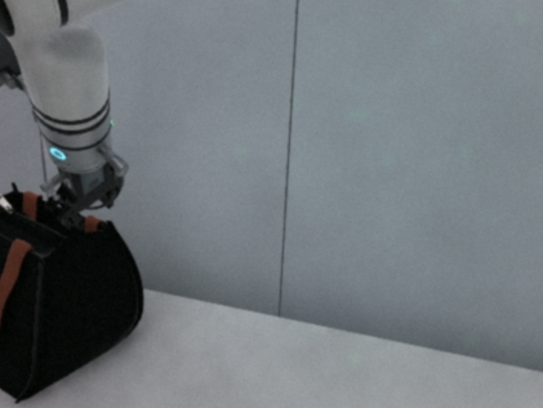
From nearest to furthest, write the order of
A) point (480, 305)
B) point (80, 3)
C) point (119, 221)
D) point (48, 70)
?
1. point (80, 3)
2. point (48, 70)
3. point (480, 305)
4. point (119, 221)

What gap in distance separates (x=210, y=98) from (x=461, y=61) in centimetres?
32.3

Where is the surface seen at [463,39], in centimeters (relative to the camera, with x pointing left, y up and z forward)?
(-22.1, 19.0, 53.1)

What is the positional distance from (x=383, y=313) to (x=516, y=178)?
0.835 feet

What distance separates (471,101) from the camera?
0.548 m

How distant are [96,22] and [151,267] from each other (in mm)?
385

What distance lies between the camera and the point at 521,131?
53.9cm

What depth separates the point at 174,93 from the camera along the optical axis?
0.646 m

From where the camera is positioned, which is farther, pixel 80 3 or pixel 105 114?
pixel 105 114

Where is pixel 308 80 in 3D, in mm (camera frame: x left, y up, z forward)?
(-48, 161, 596)

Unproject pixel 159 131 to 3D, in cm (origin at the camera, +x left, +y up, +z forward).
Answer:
(16.8, 10.9, 67.0)

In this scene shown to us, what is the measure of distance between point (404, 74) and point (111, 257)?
1.393ft

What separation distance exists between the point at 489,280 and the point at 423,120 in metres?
0.228

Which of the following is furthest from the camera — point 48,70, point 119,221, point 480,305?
point 119,221

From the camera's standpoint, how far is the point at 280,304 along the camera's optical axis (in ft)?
2.330

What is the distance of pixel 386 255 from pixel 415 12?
1.021 feet

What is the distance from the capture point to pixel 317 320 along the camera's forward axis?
0.698m

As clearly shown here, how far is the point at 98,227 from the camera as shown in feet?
1.832

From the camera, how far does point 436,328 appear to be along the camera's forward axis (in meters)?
0.641

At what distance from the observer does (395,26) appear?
54.8 cm

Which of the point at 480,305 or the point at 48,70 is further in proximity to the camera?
the point at 480,305

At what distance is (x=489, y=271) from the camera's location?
0.596 m

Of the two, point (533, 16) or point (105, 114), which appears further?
point (533, 16)
